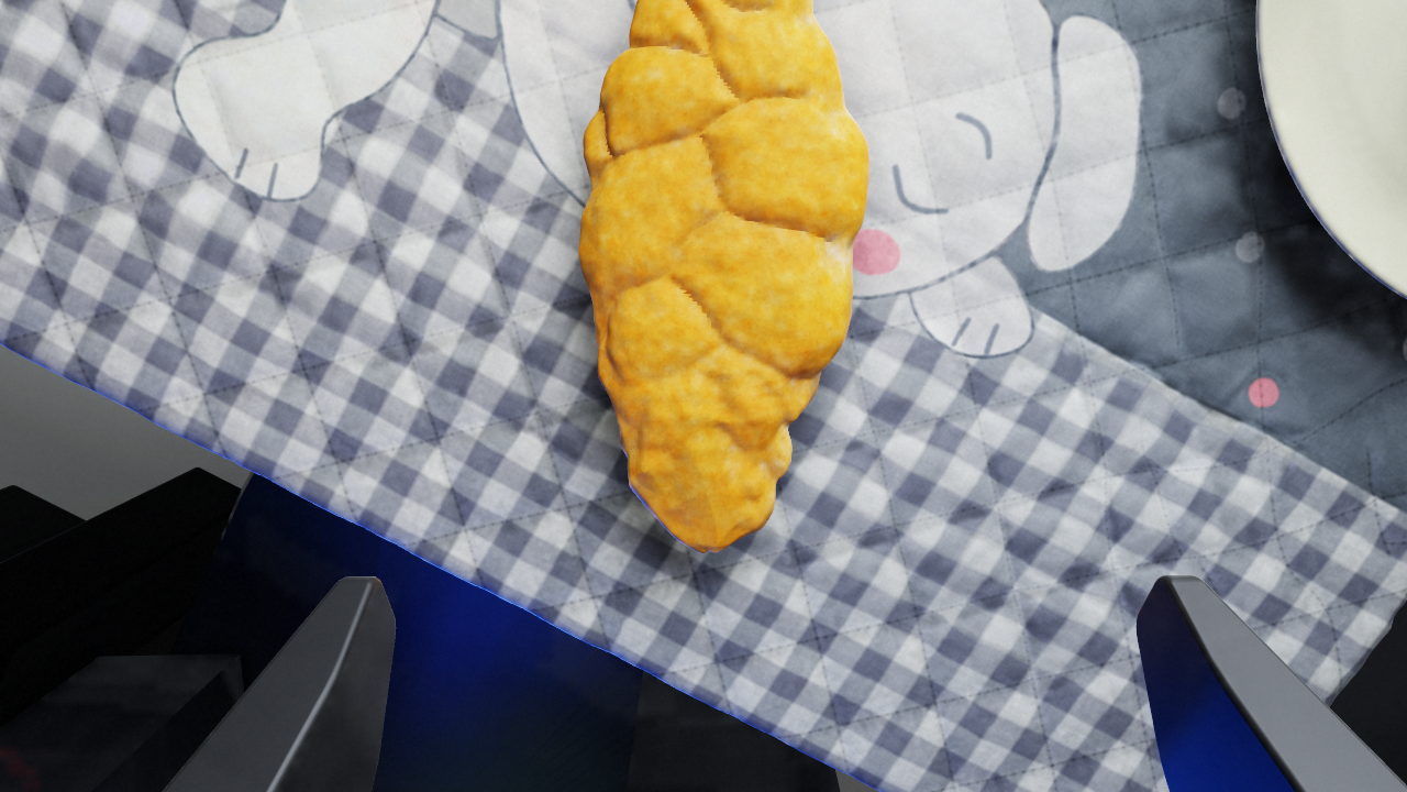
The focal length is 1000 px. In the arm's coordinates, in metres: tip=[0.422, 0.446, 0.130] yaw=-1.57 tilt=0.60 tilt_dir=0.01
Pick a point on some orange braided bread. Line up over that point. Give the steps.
Orange braided bread: at (773, 171)
Going straight down, the gripper lands at: (732, 373)
Error right in the picture ≈ 0.011 m
Error up in the picture ≈ 0.056 m
Picture right, in the arm's axes = (cos(yaw), sin(yaw)) = (cos(-1.57), sin(-1.57)) = (0.001, -1.000)
Picture up, in the arm's axes = (-sin(yaw), cos(yaw)) = (1.000, 0.001)
Move = error right × picture right + error up × picture up = 0.011 × (0.001, -1.000) + 0.056 × (1.000, 0.001) = (0.056, -0.011) m
Goal = tip + move = (0.422, 0.446) + (0.056, -0.011) = (0.478, 0.435) m
Distance to move = √(0.056² + (-0.011)²) = 0.057 m
Already lined up (within 0.02 m)? 0.057 ≥ 0.02, so no
